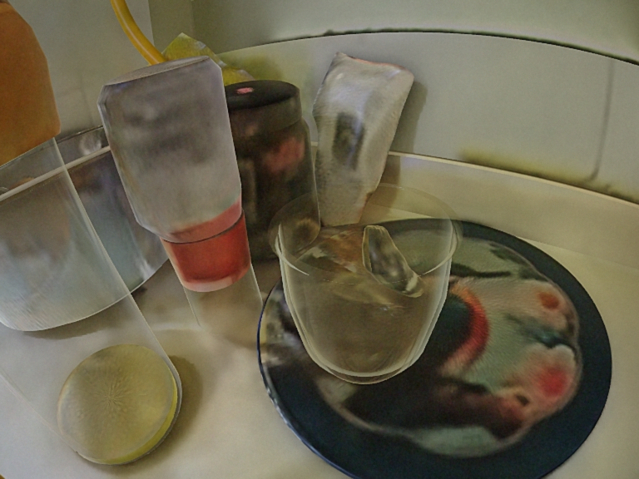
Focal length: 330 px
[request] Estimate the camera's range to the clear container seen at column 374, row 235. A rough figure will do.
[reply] Approximately 16 cm.
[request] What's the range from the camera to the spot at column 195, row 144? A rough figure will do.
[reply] 13 cm from the camera.
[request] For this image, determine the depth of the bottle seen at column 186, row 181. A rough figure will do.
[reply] I'd estimate 13 cm.
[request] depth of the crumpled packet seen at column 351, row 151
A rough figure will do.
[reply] The camera is 25 cm from the crumpled packet seen at column 351, row 151.
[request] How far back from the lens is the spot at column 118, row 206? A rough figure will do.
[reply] I'd estimate 17 cm.
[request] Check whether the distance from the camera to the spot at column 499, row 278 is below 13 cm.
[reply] no
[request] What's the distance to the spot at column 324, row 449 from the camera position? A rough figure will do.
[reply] Its depth is about 11 cm.
